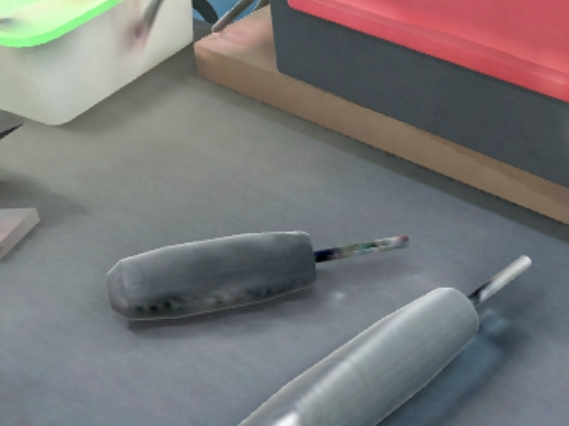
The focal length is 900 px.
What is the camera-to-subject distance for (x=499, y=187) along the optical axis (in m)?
0.263

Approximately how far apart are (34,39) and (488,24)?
0.482 ft

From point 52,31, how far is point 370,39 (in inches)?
4.18

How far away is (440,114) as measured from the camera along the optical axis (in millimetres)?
264

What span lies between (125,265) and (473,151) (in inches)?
4.17

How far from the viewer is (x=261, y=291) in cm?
23.0

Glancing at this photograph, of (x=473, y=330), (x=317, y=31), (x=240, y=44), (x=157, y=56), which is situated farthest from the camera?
(x=157, y=56)

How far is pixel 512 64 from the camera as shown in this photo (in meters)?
0.237

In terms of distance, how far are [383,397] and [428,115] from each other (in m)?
0.104

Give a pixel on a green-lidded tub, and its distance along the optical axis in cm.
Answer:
(86, 69), 32.4 cm

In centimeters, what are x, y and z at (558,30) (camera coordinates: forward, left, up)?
(22.6, -6.9, 4.6)

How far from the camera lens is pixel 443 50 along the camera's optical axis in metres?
0.250

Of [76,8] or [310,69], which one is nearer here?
[310,69]

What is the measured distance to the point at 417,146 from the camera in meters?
0.279

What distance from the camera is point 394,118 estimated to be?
28.1cm

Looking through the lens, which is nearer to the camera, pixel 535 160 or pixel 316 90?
pixel 535 160

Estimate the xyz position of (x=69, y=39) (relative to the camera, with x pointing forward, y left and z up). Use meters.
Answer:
(0.312, 0.072, 0.058)

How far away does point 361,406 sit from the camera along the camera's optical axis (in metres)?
0.189
